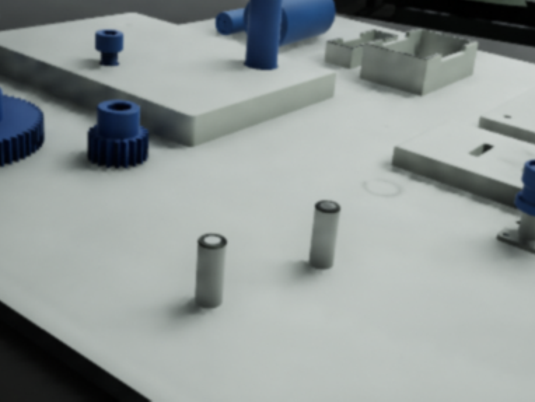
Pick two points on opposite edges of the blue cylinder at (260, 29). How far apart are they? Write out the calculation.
Actual span ≈ 1.5 cm
Edges: (248, 29), (279, 31)
Apparent span = √((279 − 248)² + (31 − 29)²) = 31 px
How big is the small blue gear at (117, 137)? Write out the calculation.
Actual span ≈ 2.7 cm
Edges: (117, 99), (117, 168)
Apparent span = 168 − 99 = 69 px
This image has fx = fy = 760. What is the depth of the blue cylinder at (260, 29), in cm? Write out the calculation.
Distance from the camera = focal length × actual span ÷ apparent span = 760 × 1.5 ÷ 31 = 36.8 cm
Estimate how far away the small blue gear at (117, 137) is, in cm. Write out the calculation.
Distance from the camera = focal length × actual span ÷ apparent span = 760 × 2.7 ÷ 69 = 29.7 cm
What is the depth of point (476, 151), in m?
0.315
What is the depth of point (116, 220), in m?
0.243
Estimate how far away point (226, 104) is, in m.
0.318
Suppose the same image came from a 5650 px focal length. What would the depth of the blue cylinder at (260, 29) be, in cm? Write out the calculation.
Distance from the camera = focal length × actual span ÷ apparent span = 5650 × 1.5 ÷ 31 = 273.4 cm
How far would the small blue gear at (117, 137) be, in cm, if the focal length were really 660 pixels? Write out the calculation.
Distance from the camera = focal length × actual span ÷ apparent span = 660 × 2.7 ÷ 69 = 25.8 cm
